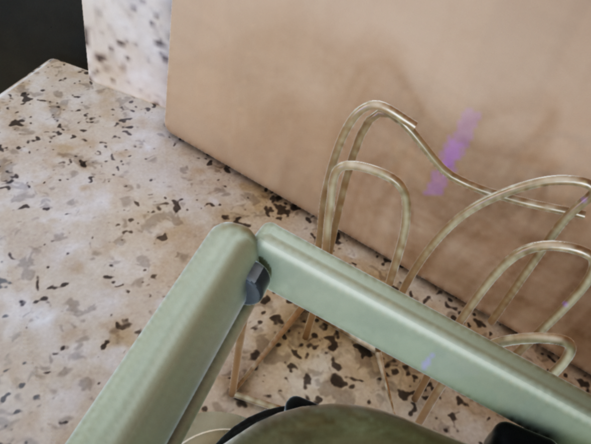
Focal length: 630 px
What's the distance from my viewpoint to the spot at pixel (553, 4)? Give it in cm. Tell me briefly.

Depth: 28.0 centimeters.

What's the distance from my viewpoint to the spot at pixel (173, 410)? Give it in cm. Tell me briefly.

Depth: 14.3 centimeters.

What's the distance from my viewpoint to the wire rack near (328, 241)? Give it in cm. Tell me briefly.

Depth: 29.6 centimeters.

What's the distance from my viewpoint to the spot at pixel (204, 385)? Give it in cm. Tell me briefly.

Depth: 16.5 centimeters.

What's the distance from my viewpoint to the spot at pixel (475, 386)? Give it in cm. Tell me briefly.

Depth: 18.6 centimeters.

